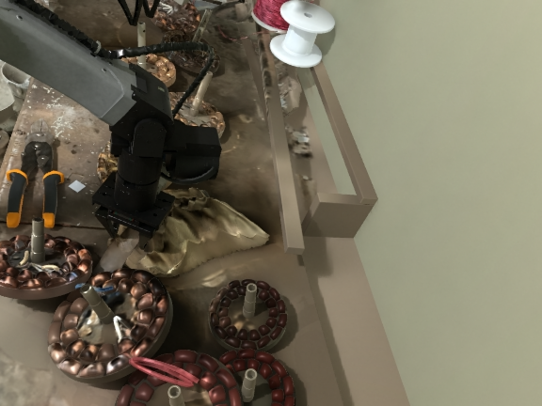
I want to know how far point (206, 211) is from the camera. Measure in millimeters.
820
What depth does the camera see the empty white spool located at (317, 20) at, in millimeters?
1169
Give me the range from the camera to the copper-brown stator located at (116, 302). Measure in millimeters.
674
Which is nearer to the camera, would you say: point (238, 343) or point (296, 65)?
point (238, 343)
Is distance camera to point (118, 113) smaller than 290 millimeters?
no
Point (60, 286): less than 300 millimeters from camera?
no
